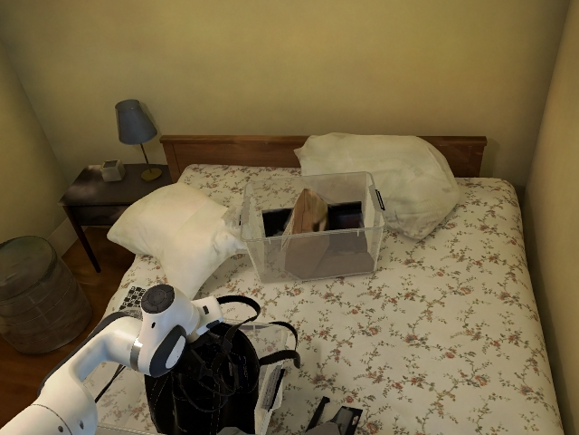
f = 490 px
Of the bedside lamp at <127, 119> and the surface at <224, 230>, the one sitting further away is the bedside lamp at <127, 119>.
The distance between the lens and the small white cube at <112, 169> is 2.9 metres.
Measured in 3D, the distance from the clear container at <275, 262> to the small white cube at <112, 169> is 1.6 metres.
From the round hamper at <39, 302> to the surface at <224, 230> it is 1.2 metres.
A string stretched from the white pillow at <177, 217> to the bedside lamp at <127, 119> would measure 1.0 metres.
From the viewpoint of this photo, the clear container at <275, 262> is 1.8 metres away.
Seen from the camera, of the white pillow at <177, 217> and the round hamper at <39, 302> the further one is the round hamper.
